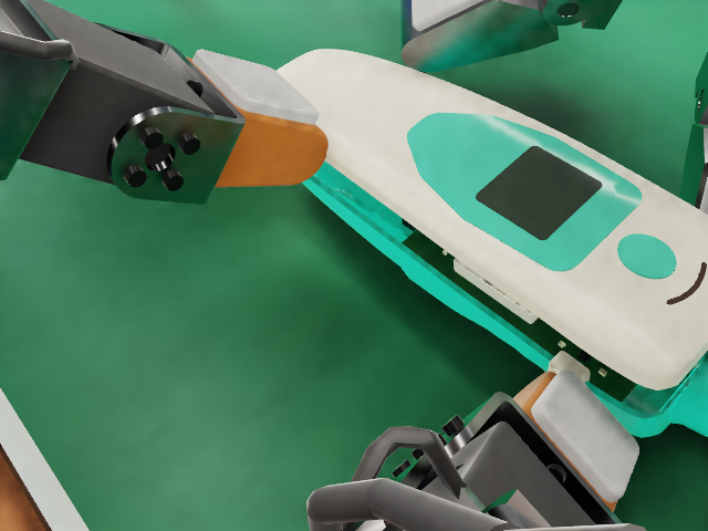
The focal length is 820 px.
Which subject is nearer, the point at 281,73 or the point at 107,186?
the point at 281,73

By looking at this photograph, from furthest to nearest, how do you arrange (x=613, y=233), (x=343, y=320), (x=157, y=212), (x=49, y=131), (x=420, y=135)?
(x=157, y=212), (x=343, y=320), (x=420, y=135), (x=613, y=233), (x=49, y=131)

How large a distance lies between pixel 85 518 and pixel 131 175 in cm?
8.0

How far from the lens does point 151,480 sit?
185 mm

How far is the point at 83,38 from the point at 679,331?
4.81 inches

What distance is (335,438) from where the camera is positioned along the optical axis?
7.48 inches

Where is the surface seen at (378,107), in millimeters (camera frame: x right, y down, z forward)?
(6, -38, 195)

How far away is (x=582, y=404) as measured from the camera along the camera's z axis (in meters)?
0.163

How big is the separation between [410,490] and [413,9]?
0.148 m

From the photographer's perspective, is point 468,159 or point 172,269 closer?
point 468,159

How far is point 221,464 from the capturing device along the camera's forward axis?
187 millimetres

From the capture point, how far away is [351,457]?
0.187 meters

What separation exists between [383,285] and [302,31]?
0.388 feet

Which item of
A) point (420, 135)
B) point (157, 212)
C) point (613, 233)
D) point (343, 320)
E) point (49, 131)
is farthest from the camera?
point (157, 212)

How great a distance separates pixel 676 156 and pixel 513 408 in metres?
0.128

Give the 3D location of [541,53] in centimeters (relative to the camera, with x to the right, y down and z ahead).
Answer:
(6.4, -7.2, 27.7)

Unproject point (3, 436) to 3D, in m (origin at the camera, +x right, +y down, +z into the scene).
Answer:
(-0.083, 0.041, 0.194)

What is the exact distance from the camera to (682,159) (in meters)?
0.242

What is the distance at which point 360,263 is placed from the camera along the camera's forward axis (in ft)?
0.730

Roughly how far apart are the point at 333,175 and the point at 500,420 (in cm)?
9.5

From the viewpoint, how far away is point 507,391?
0.643 feet

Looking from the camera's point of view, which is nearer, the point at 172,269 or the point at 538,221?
the point at 538,221

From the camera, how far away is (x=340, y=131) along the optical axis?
0.192 m
